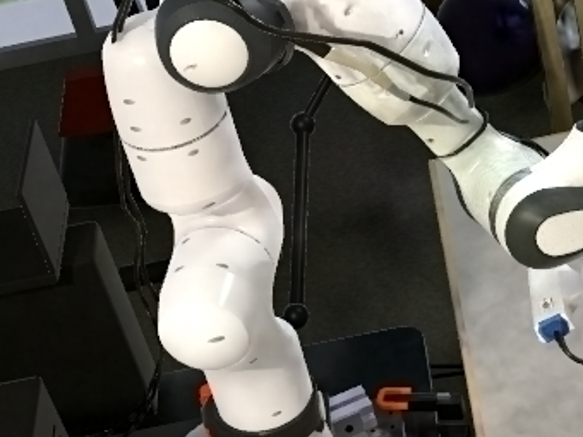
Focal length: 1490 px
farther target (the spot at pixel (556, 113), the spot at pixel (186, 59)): The spot at pixel (556, 113).
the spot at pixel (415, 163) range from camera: 3.6 m.
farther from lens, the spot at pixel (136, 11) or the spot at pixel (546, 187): The spot at pixel (136, 11).
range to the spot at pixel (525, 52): 3.0 m.
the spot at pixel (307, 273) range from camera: 3.4 m.
